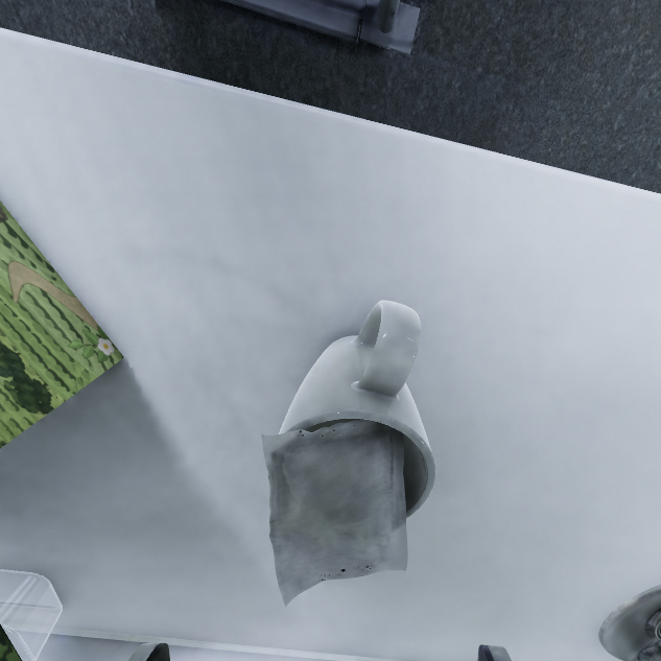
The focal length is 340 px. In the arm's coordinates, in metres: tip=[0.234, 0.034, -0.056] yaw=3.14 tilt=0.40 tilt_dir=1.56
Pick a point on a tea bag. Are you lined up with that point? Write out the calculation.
Tea bag: at (319, 500)
Where the gripper would land: (334, 525)
Offset right in the image ≈ -0.005 m
Offset up in the image ≈ 0.014 m
Image right, in the arm's axes = (cos(yaw), sin(yaw)) = (cos(3.14), sin(3.14)) = (-1.000, 0.002)
Image up, in the arm's axes = (-sin(yaw), cos(yaw)) = (-0.002, -1.000)
Move = offset right × image right + offset up × image up = -0.005 × (-1.000, 0.002) + 0.014 × (-0.002, -1.000) = (0.005, -0.014) m
New position = tip + move = (0.234, 0.034) + (0.005, -0.014) = (0.239, 0.020) m
Distance to move = √(0.005² + (-0.014)²) = 0.015 m
Lined up (within 0.02 m)? 0.015 < 0.02, so yes
